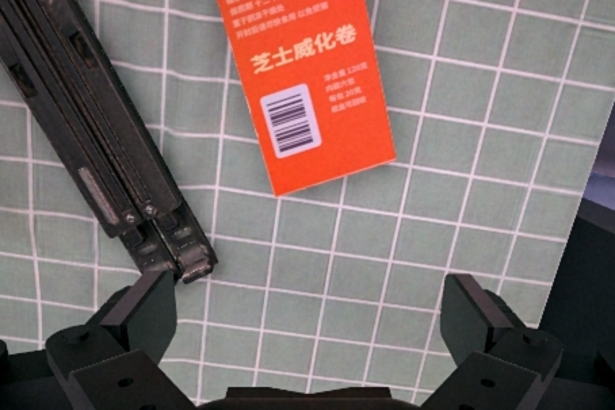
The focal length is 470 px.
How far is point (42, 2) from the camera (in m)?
0.291
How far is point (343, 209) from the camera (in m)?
0.358
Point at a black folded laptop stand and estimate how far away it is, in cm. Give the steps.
Location: (129, 181)
Opposite edges: (55, 152), (135, 108)
Span in the image = √((135 - 55)² + (152 - 108)²) = 91 px
Actual span ≈ 6.3 cm
Depth = focal length · actual span / span in the image = 470 · 6.3 / 91 = 32.5 cm
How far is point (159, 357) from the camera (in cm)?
13.2
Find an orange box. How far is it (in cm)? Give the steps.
Location: (327, 95)
Opposite edges: (243, 92), (375, 54)
Span in the image = √((375 - 243)² + (92 - 54)²) = 137 px
Actual span ≈ 8.2 cm
Depth = focal length · actual span / span in the image = 470 · 8.2 / 137 = 28.1 cm
